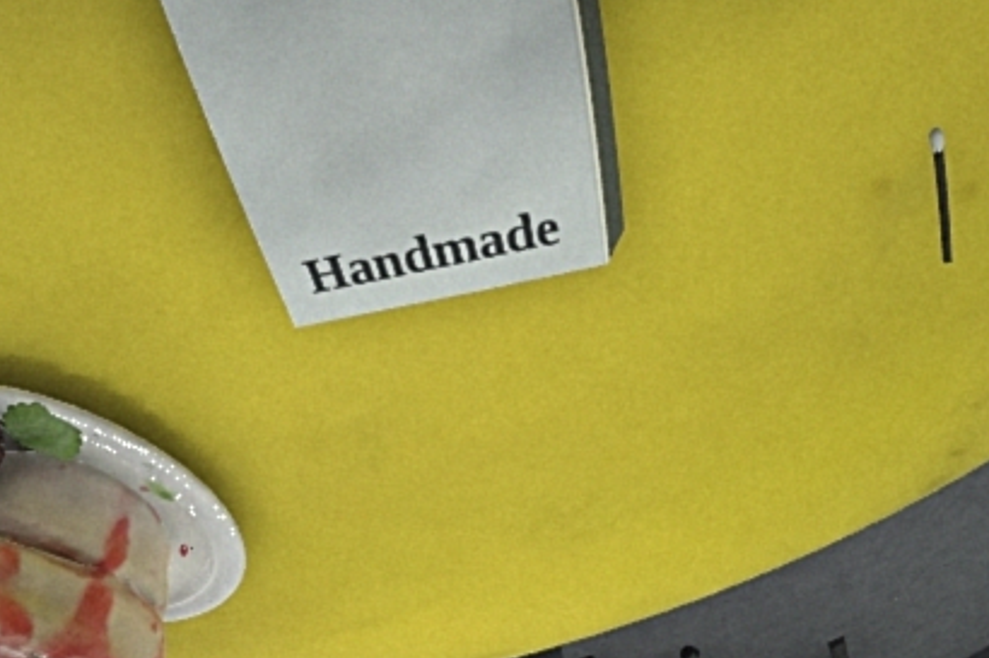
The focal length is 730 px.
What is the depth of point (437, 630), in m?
0.257
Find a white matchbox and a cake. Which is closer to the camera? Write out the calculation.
White matchbox: at (391, 119), depth ≈ 12.3 cm
Cake: at (78, 529), depth ≈ 16.3 cm
Depths: 12.3 < 16.3
Answer: white matchbox
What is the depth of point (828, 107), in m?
0.134
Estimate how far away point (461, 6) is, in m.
0.111
